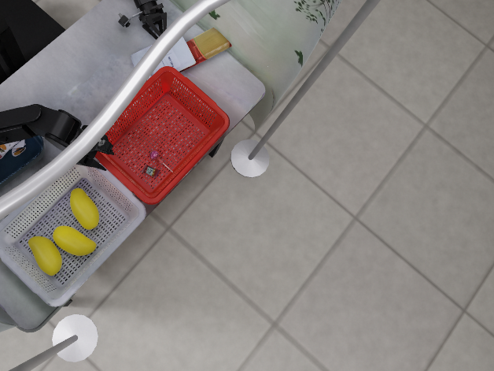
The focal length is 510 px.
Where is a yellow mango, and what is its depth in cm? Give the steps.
Position in the image: (84, 209)
Opposite edges: (71, 190), (95, 226)
Span in the image = sqrt((95 - 71)^2 + (226 - 190)^2) = 43 px
True span: about 12.2 cm
Distance from the camera = focal length * true span / span in the image = 510 * 12.2 / 43 = 144.7 cm
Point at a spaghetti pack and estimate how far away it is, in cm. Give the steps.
Position in the image: (215, 43)
Opposite edges: (194, 37), (206, 59)
Span in the image = sqrt((206 - 194)^2 + (59 - 37)^2) = 25 px
True span: about 8.4 cm
Distance from the camera = focal length * true span / span in the image = 510 * 8.4 / 25 = 171.4 cm
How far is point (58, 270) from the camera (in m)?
1.376
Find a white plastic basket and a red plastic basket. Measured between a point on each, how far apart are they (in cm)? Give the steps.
White plastic basket: pixel (64, 291), depth: about 131.1 cm
Red plastic basket: pixel (150, 195), depth: about 144.6 cm
Offset across the image: about 31.3 cm
Depth offset = 144.6 - 131.1 = 13.5 cm
Distance = sqrt(offset across the image^2 + depth offset^2) = sqrt(31.3^2 + 13.5^2) = 34.1 cm
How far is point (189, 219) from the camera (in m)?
2.232
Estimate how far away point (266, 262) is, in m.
2.210
